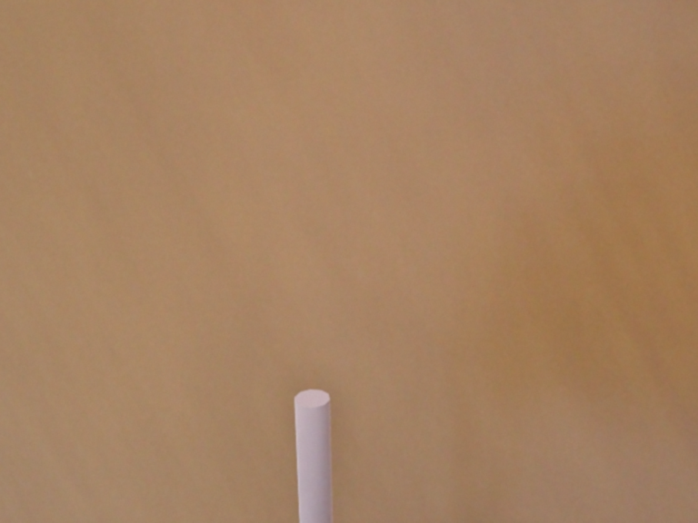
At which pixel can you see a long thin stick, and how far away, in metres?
(311, 418), 0.095 metres

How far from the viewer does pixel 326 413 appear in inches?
3.76

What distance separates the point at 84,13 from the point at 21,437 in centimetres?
9.2

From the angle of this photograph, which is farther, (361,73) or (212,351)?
(212,351)

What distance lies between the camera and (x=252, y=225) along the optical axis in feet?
0.456

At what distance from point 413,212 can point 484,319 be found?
0.063ft

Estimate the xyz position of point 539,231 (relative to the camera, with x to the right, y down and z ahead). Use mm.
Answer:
(26, -4, 119)

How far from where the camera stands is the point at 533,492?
0.134 meters

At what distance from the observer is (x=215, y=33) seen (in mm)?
130

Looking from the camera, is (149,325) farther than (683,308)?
Yes

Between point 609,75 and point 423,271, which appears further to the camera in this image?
point 423,271

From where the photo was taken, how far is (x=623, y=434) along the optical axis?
124 millimetres

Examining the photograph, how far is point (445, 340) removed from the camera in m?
0.131

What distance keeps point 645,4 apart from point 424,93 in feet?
0.102

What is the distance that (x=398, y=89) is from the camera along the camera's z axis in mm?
120

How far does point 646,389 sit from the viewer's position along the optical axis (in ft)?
0.393

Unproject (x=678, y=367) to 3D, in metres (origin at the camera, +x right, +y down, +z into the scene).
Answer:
(0.045, 0.015, 0.117)

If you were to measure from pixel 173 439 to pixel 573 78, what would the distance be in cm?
10.0
